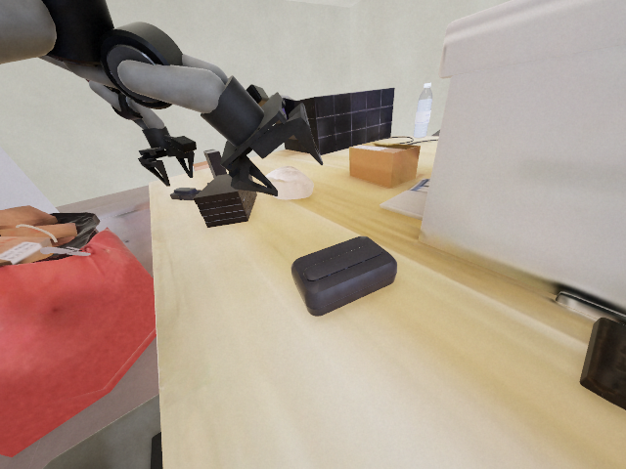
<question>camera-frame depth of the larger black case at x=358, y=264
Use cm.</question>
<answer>22.1 centimeters from the camera.</answer>
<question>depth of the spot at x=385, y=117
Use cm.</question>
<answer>103.2 centimeters from the camera.</answer>
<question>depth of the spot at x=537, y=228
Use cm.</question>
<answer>19.1 centimeters from the camera.</answer>
